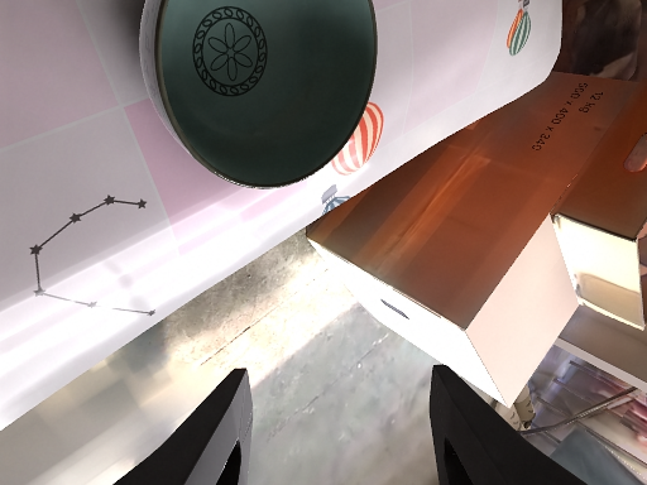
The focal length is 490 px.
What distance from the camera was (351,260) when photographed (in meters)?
0.883

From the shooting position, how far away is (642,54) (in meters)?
1.130

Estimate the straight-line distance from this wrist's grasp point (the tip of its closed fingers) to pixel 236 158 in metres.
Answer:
0.157

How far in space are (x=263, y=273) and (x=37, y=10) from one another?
0.770m

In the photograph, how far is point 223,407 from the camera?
3.48 inches

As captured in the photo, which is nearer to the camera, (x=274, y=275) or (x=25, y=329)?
(x=25, y=329)

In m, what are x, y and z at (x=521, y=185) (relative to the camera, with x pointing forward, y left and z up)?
(0.799, -0.321, 0.093)

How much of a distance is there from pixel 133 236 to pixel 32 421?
2.204ft

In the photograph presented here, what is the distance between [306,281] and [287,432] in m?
0.405

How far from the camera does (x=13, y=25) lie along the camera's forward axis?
0.188 m

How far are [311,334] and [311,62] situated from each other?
0.896 metres

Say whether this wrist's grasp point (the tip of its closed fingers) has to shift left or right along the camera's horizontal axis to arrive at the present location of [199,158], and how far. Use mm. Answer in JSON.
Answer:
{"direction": "left", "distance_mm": 54}

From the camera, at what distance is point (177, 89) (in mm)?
225

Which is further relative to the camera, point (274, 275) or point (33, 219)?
point (274, 275)

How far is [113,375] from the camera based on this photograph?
0.816 meters

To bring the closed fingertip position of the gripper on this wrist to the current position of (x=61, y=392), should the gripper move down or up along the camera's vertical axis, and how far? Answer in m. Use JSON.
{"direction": "down", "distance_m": 0.201}

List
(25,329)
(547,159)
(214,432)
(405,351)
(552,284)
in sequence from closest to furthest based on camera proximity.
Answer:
(214,432), (25,329), (547,159), (552,284), (405,351)

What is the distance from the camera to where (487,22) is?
1.208 feet

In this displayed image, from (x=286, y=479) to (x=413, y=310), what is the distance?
67.9 centimetres

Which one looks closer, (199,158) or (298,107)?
(199,158)

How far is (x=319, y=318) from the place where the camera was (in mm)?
1101

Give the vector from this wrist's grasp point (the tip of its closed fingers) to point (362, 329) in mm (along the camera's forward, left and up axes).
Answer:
(1110, -92, -182)

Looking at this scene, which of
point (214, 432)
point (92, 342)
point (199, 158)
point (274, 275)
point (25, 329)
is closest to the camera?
point (214, 432)

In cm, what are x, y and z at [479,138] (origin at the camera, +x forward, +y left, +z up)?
(89.6, -28.4, 18.9)

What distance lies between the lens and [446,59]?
0.357m

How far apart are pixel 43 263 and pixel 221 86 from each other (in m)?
0.118

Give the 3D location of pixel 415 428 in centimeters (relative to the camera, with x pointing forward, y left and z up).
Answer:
(160.8, -29.9, -60.8)
